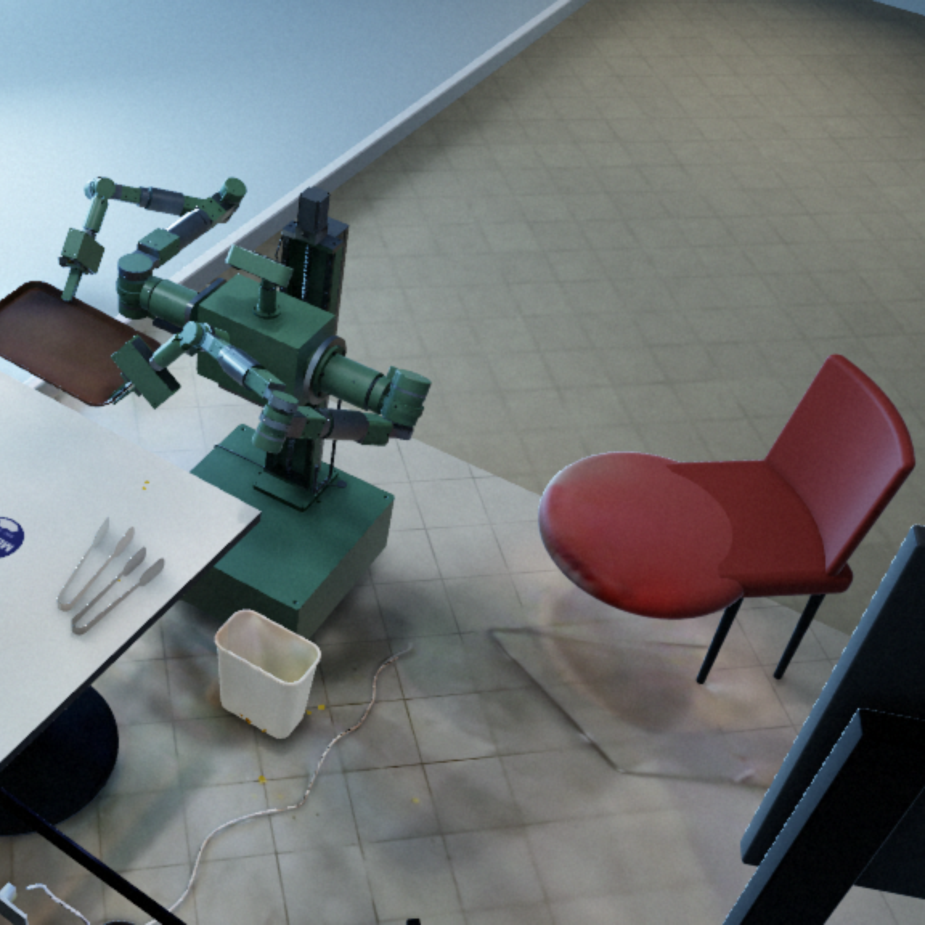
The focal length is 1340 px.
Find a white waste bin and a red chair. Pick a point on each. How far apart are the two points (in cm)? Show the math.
White waste bin: at (252, 638), depth ≈ 335.6 cm
Red chair: at (787, 521), depth ≈ 336.9 cm
Offset across the image ≈ 137.8 cm
Depth offset = 336.9 − 335.6 = 1.3 cm
Total distance = √(offset across the image² + depth offset²) = √(137.8² + 1.3²) = 137.8 cm
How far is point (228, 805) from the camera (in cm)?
318.4
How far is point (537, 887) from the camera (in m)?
3.088
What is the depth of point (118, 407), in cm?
421.5
